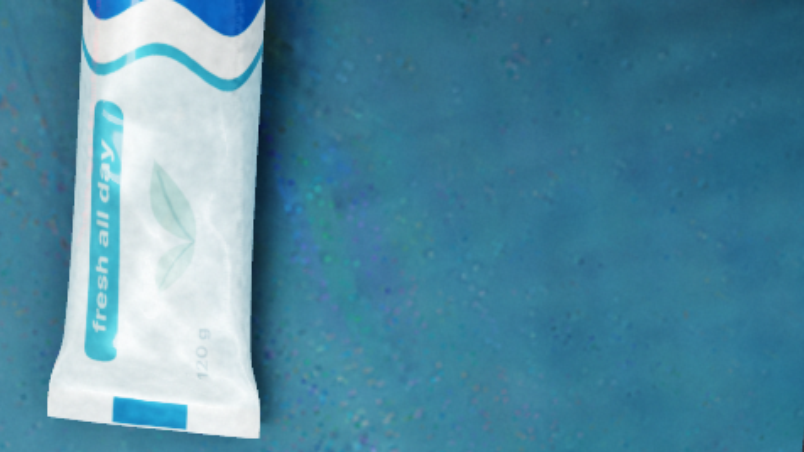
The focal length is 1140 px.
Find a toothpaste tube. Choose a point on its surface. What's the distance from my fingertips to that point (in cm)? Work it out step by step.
Where the fingertips would meet: pixel (371, 418), depth ≈ 9.4 cm
Toothpaste tube: pixel (149, 290), depth ≈ 25.7 cm
Forward = object depth - fingertip depth = 25.7 - 9.4 = 16.3 cm
Right of the fingertips ≈ -5.5 cm
Down from the fingertips ≈ -1.2 cm
Distance = √(forward² + right² + down²) = √(16.3² + (-5.5)² + (-1.2)²) = 17.2 cm
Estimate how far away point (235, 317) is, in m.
0.266
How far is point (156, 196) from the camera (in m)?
0.243
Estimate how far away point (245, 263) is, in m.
0.261
